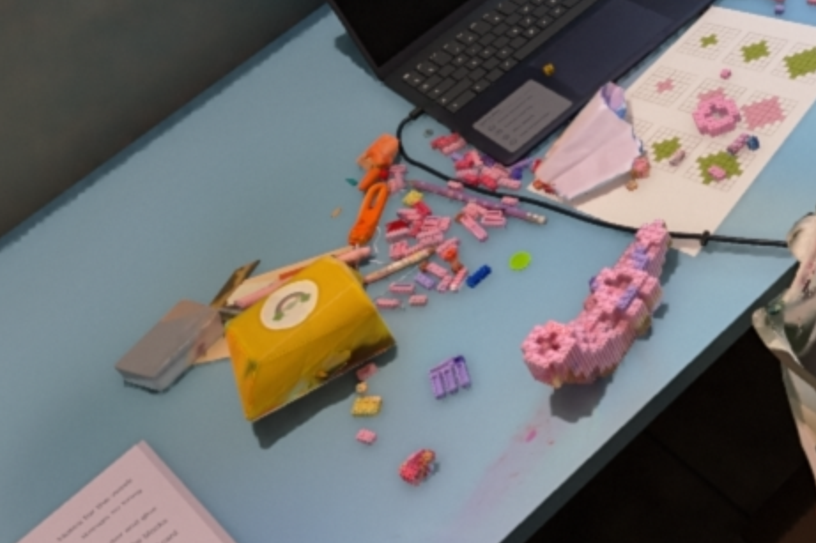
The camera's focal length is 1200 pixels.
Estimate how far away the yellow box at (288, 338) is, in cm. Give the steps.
Real span ~ 12.1 cm
Edges: (233, 369), (367, 296)
Span in pixels = sqrt((367 - 233)**2 + (369 - 296)**2) = 153 px
Depth = focal length * real span / span in pixels = 1200 * 12.1 / 153 = 94.9 cm
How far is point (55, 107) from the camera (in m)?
1.31
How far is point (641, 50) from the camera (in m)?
1.17
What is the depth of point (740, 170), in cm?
101.4
